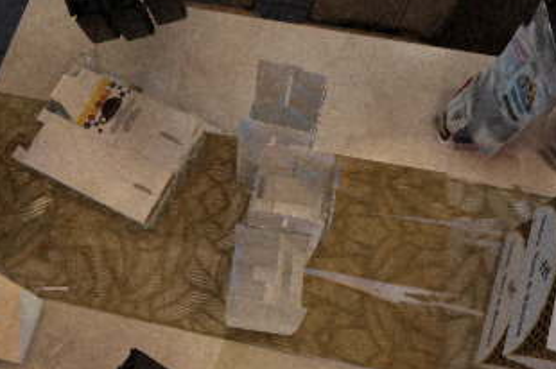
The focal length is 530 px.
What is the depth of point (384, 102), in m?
0.956
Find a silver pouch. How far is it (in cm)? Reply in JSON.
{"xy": [501, 104], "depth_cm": 83.4}
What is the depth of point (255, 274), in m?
0.840
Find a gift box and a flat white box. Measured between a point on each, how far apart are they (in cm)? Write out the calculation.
Gift box: at (264, 296), depth ≈ 82.8 cm
Flat white box: at (115, 131), depth ≈ 89.9 cm
Difference in the image plane ≈ 36.4 cm
Depth difference = 89.9 - 82.8 = 7.1 cm
Straight-line distance = √(difference in the image plane² + depth difference²) = √(36.4² + 7.1²) = 37.1 cm
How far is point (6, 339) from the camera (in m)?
0.728
